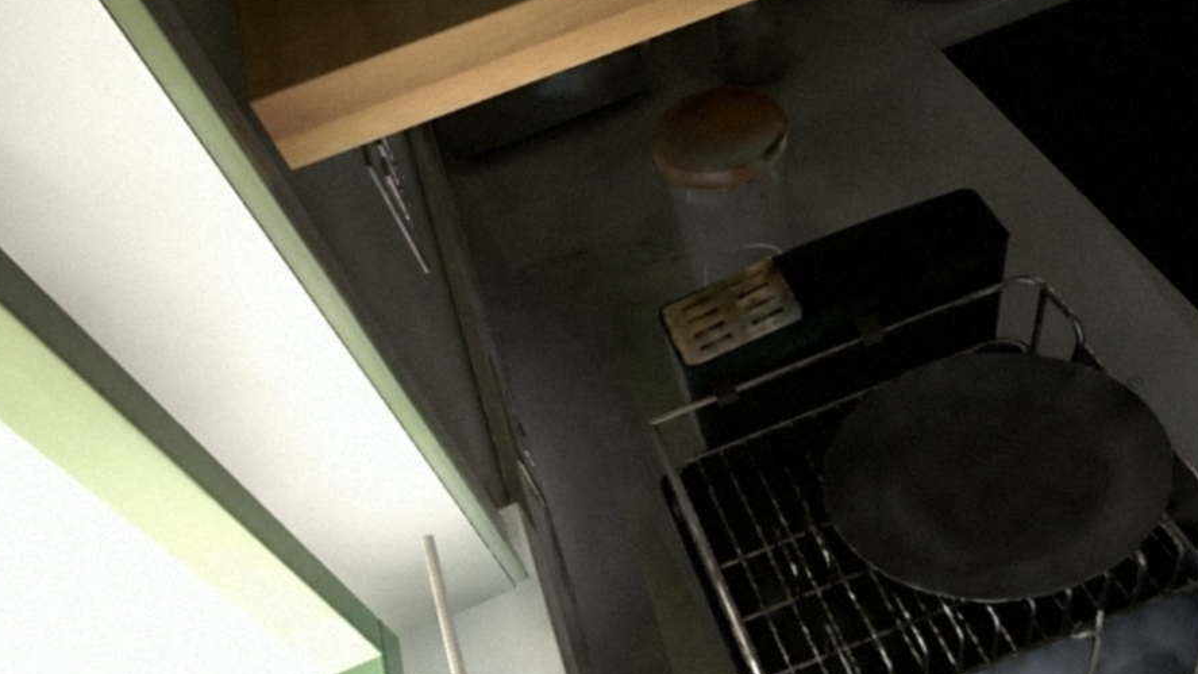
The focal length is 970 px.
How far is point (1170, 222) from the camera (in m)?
1.723
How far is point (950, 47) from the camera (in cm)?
127.6
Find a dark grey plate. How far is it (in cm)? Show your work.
Pixel: (1024, 445)
Opposite edges: (821, 476), (1175, 476)
Apparent span = 1175 − 821 = 354 px
Real span ≈ 22.8 cm
Depth = focal length × real span / apparent span = 970 × 22.8 / 354 = 62.5 cm
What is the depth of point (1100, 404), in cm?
68.4
